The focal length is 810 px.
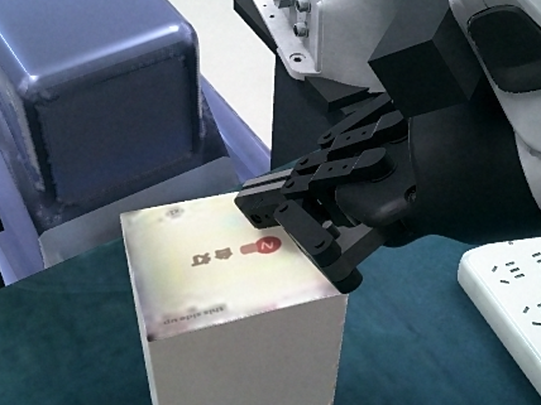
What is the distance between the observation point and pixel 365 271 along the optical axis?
674 mm

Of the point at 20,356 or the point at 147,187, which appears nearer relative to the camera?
the point at 20,356

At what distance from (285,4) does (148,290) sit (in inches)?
20.14

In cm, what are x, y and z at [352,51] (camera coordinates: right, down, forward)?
(8.0, -14.9, 79.8)

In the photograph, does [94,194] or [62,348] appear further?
[94,194]

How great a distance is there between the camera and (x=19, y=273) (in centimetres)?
109.0

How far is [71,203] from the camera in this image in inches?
35.58

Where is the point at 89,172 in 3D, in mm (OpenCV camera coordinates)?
(-200, -34, 889)

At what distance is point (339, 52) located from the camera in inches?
31.58

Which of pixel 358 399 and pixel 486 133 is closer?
pixel 486 133

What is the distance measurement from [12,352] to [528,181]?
1.491 feet

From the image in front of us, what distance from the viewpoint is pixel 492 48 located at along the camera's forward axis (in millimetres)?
259

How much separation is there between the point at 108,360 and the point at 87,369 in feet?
0.053

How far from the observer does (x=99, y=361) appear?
608mm

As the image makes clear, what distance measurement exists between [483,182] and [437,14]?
67 millimetres

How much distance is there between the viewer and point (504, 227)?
307 mm

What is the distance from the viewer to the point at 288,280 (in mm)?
409
